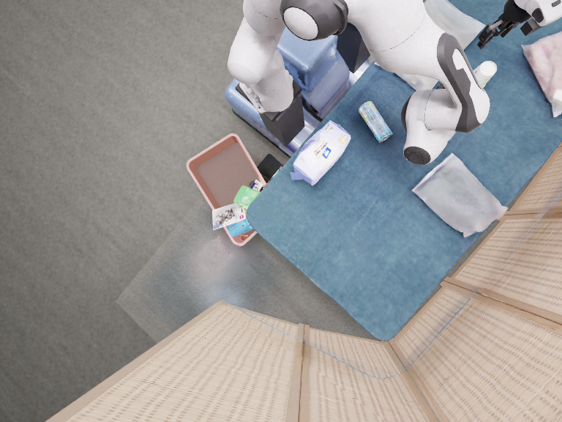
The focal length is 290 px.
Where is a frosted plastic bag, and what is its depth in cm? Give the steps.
Position in the image: (465, 195)
Opposite edges: (431, 170), (487, 226)
Apparent size = sqrt((487 - 431)^2 + (226 - 170)^2) = 79 px
Physical size ≈ 25.8 cm
Distance = focal length * physical size / apparent size = 290 * 25.8 / 79 = 94.7 cm
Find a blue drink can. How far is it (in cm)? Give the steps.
Position in the image: (375, 124)
Opposite edges: (363, 104), (386, 139)
Apparent size = sqrt((386 - 363)^2 + (139 - 104)^2) = 42 px
Physical size ≈ 15.4 cm
Distance = focal length * physical size / apparent size = 290 * 15.4 / 42 = 106.3 cm
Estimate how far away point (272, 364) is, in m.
1.133
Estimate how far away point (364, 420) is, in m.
0.894
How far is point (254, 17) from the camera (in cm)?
63.0
